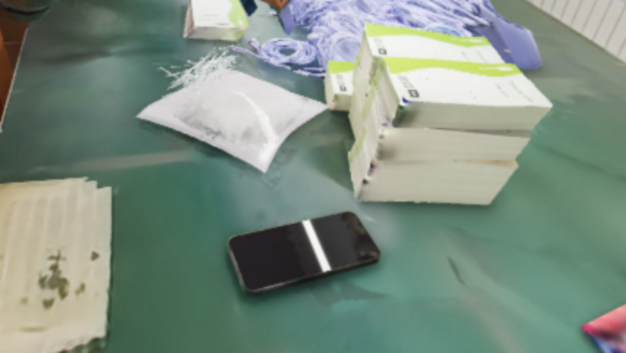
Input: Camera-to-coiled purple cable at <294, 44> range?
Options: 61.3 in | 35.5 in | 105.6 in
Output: 35.5 in
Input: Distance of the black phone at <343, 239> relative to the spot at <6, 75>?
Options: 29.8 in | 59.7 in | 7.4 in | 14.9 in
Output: 29.8 in
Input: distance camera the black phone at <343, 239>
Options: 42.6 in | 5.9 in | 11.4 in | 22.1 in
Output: 22.1 in
